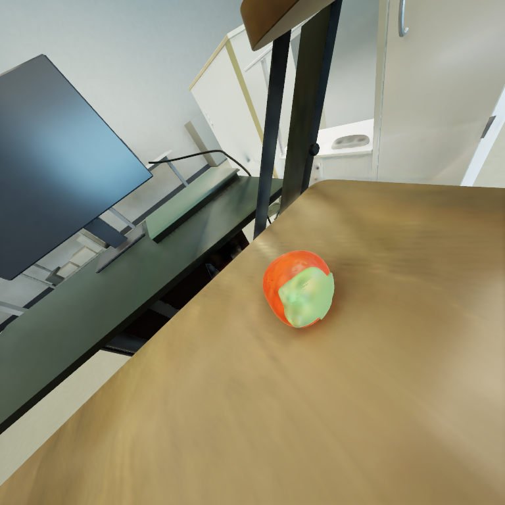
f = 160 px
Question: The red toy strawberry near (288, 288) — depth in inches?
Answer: 2.9

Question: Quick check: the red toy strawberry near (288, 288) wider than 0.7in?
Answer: yes

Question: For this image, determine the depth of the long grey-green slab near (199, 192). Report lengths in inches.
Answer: 22.0

